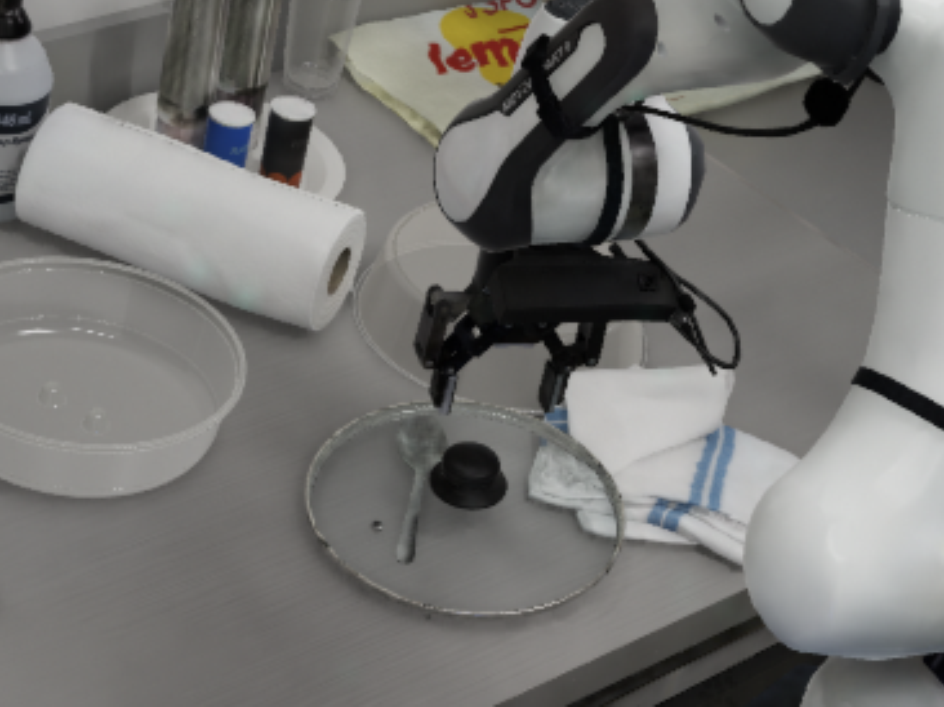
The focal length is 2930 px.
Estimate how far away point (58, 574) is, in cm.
212.1
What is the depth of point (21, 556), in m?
2.13
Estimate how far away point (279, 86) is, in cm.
278.3
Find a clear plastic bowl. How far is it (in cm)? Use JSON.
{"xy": [148, 406], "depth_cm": 230.8}
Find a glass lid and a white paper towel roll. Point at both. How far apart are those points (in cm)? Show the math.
Glass lid: pixel (452, 545), depth ≈ 217.4 cm
White paper towel roll: pixel (166, 233), depth ≈ 241.4 cm
Difference across the image ≈ 32.3 cm
Depth difference = 241.4 - 217.4 = 24.0 cm
Straight-line distance = √(difference across the image² + depth difference²) = √(32.3² + 24.0²) = 40.2 cm
